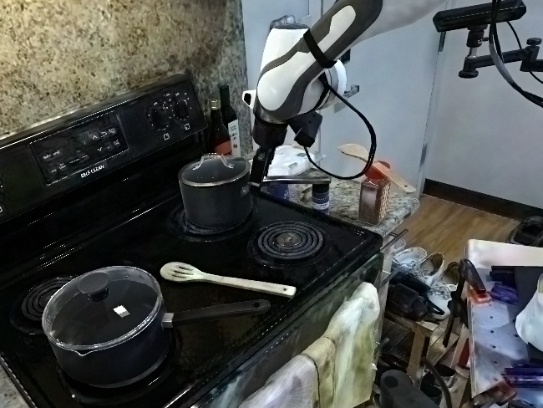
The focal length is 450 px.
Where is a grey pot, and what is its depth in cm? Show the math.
Position in the image: (229, 207)
Edge pixels: (183, 206), (252, 196)
Span in pixels = √((252 - 183)² + (206 - 196)²) = 70 px
True span ≈ 16.9 cm
Distance = focal length × true span / span in pixels = 450 × 16.9 / 70 = 108.6 cm
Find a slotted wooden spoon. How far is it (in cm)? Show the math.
Position in the image: (272, 288)
Edge pixels: (160, 269), (295, 291)
Span in pixels = √((295 - 160)² + (291 - 269)²) = 137 px
True span ≈ 29.9 cm
Distance = focal length × true span / span in pixels = 450 × 29.9 / 137 = 98.2 cm
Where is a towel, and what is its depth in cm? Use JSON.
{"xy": [352, 359], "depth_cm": 103.7}
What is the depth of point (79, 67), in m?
1.07
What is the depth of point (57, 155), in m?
1.02
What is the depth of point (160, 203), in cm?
124.9
